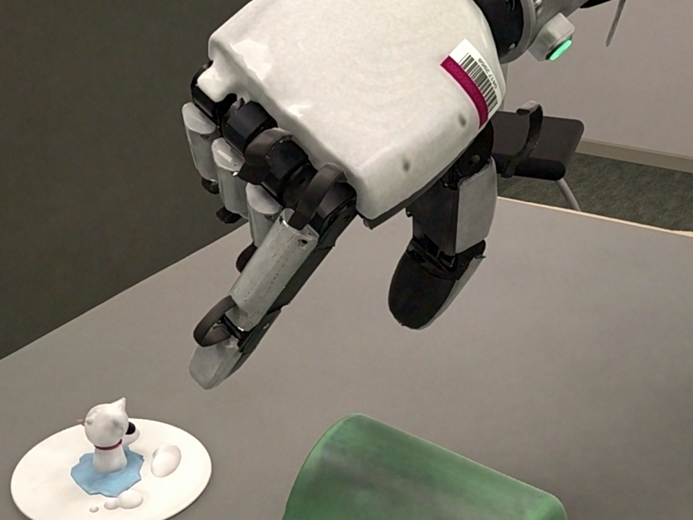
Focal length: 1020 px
How far away from the viewer does the white oval disc at 148,490 sit?
=> Roughly 53.7cm from the viewpoint.
Q: distance between the white oval disc at 148,490 and the spot at pixel 151,404?
=> Best guess: 9.6cm.
Work out how far the spot at pixel 366,164 is from the camera's viewpoint.
=> Roughly 34.3cm.
camera to the spot at pixel 65,349 distance pls
=> Depth: 68.6cm.
